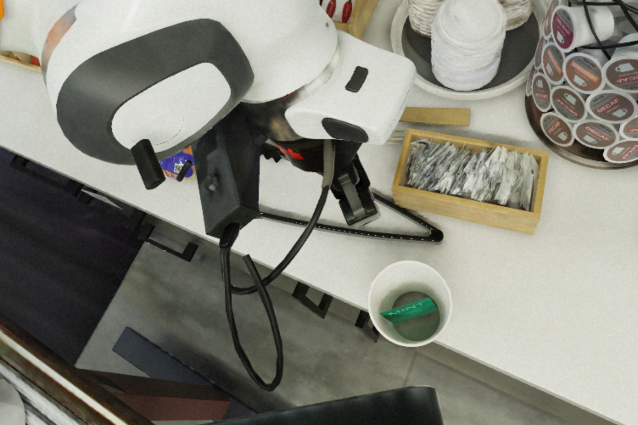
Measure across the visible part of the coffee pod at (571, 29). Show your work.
Actual span ≈ 4.5 cm
Endpoints: (562, 5), (577, 46)
Apparent span = √((577 - 562)² + (46 - 5)²) = 44 px
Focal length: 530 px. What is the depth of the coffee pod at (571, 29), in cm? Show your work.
Distance from the camera = focal length · actual span / apparent span = 530 · 4.5 / 44 = 54.2 cm
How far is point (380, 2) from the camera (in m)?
0.888
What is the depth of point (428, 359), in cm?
142.2
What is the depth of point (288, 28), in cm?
31.4
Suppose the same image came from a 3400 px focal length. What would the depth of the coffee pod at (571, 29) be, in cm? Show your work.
Distance from the camera = focal length · actual span / apparent span = 3400 · 4.5 / 44 = 347.7 cm
